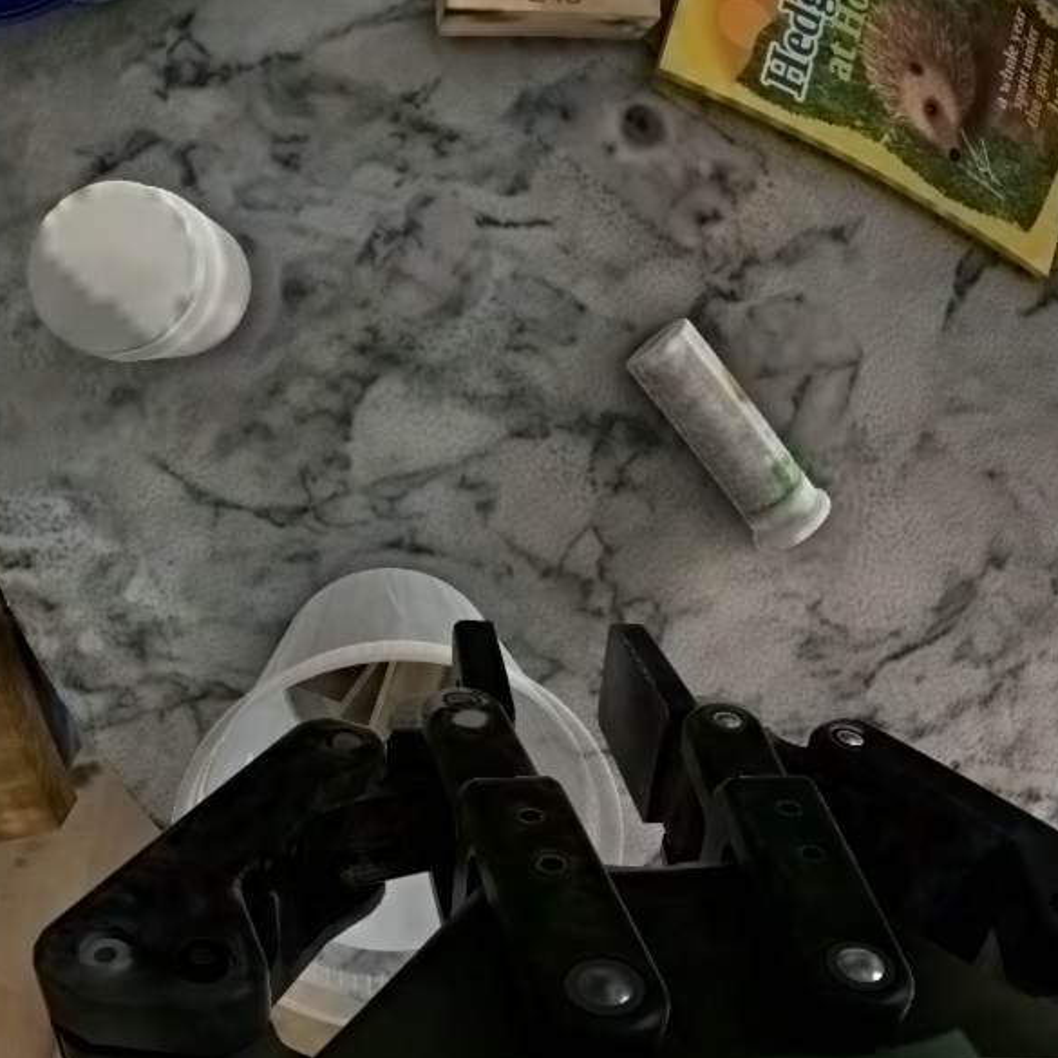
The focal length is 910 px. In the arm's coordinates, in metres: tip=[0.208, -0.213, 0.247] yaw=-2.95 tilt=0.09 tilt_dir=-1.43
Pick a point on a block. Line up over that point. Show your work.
Block: pixel (525, 9)
Where the gripper would land: (459, 507)
Offset right in the picture ≈ 0.016 m
Offset up in the picture ≈ 0.181 m
Picture right, in the arm's axes = (cos(yaw), sin(yaw)) = (cos(-2.95), sin(-2.95)) = (-0.982, -0.190)
Picture up, in the arm's axes = (-sin(yaw), cos(yaw)) = (0.190, -0.982)
Move = offset right × picture right + offset up × picture up = 0.016 × (-0.982, -0.190) + 0.181 × (0.190, -0.982) = (0.019, -0.181) m
Target = tip + move = (0.208, -0.213) + (0.019, -0.181) = (0.227, -0.394) m
Distance to move = √(0.019² + (-0.181)²) = 0.182 m
Lined up to begin with (within 0.02 m)? 0.182 ≥ 0.02, so no
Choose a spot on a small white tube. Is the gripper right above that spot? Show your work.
Small white tube: pixel (727, 440)
Where the gripper would land: (459, 507)
Offset right in the picture ≈ 0.092 m
Offset up in the picture ≈ 0.033 m
Picture right, in the arm's axes = (cos(yaw), sin(yaw)) = (cos(-2.95), sin(-2.95)) = (-0.982, -0.190)
Picture up, in the arm's axes = (-sin(yaw), cos(yaw)) = (0.190, -0.982)
Move = offset right × picture right + offset up × picture up = 0.092 × (-0.982, -0.190) + 0.033 × (0.190, -0.982) = (-0.084, -0.050) m
Target = tip + move = (0.208, -0.213) + (-0.084, -0.050) = (0.124, -0.263) m
Distance to move = √((-0.084)² + (-0.050)²) = 0.098 m
Lined up (within 0.02 m)? 0.098 ≥ 0.02, so no
